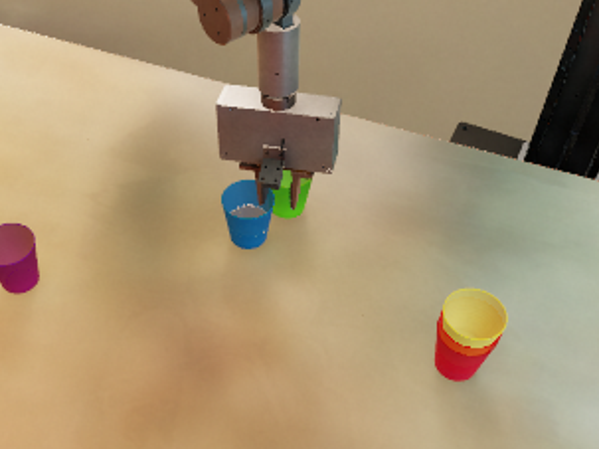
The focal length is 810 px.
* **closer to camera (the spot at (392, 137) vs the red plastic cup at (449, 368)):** The red plastic cup at (449, 368)
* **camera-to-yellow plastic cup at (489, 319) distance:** 1015 mm
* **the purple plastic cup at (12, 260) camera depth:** 1124 mm
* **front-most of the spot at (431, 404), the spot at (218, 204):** The spot at (431, 404)
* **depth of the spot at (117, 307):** 1097 mm
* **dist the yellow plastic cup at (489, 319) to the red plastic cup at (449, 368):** 78 mm
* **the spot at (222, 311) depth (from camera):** 1101 mm
